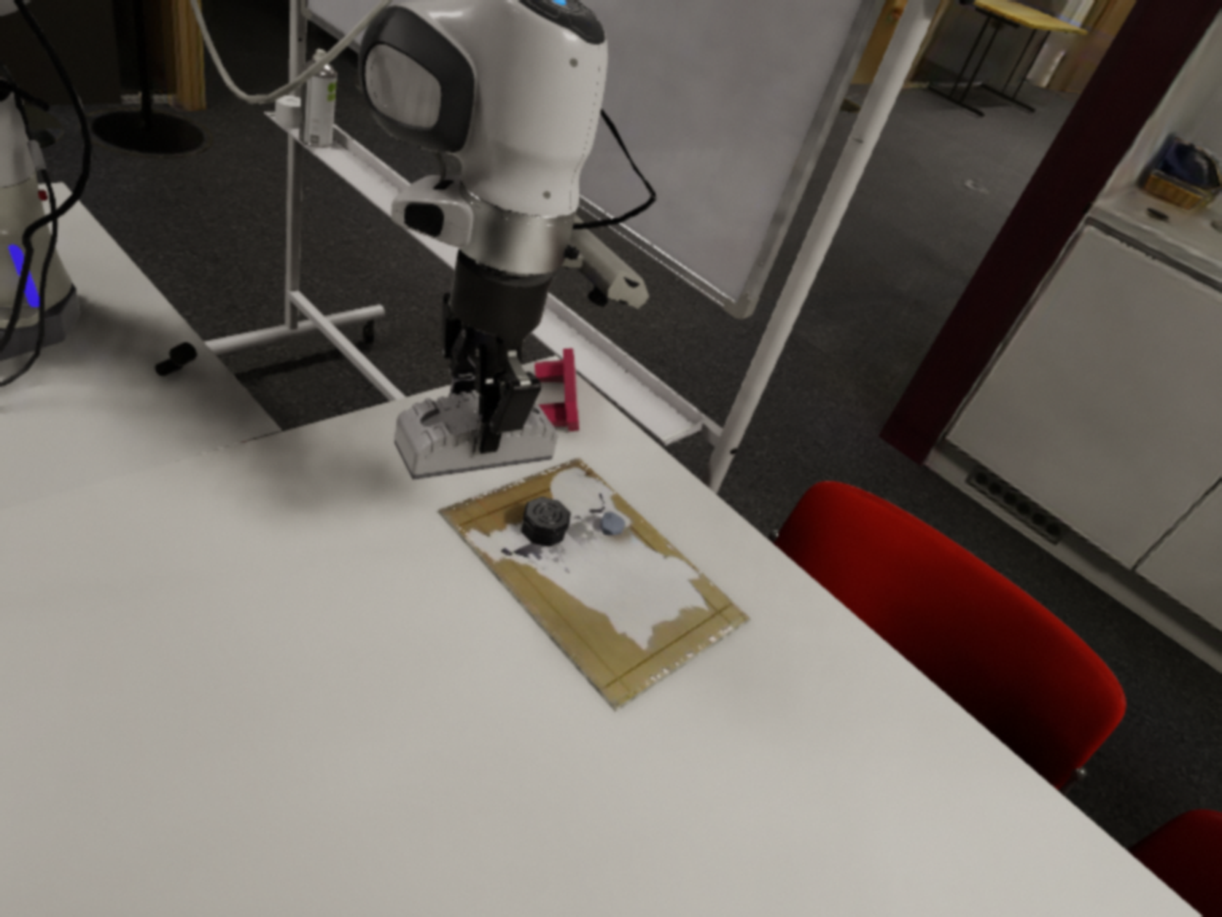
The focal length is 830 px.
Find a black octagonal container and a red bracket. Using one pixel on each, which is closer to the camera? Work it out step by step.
Black octagonal container: pixel (549, 524), depth ≈ 89.4 cm
Red bracket: pixel (546, 374), depth ≈ 113.6 cm
Comparison: 89.4 < 113.6
Closer: black octagonal container
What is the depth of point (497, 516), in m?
0.921
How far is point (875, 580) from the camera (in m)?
1.110
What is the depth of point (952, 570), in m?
1.050
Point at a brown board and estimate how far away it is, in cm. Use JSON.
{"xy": [586, 589], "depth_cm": 87.2}
